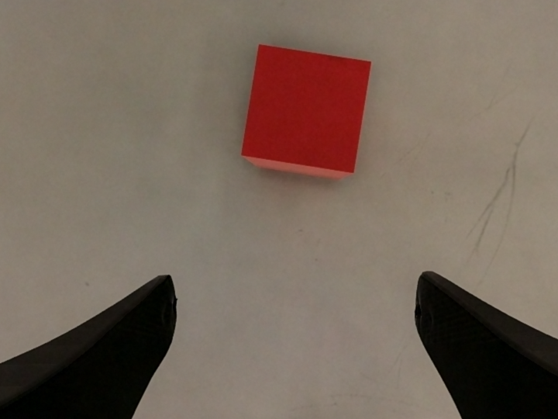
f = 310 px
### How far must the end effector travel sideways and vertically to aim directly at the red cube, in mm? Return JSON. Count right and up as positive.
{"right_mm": 5, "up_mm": 55}

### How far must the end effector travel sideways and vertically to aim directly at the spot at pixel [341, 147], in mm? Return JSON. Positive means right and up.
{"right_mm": 20, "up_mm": 52}

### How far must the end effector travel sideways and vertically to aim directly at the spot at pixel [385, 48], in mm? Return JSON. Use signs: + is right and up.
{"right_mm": 55, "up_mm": 100}

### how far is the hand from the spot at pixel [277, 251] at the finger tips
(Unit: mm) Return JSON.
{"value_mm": 72}

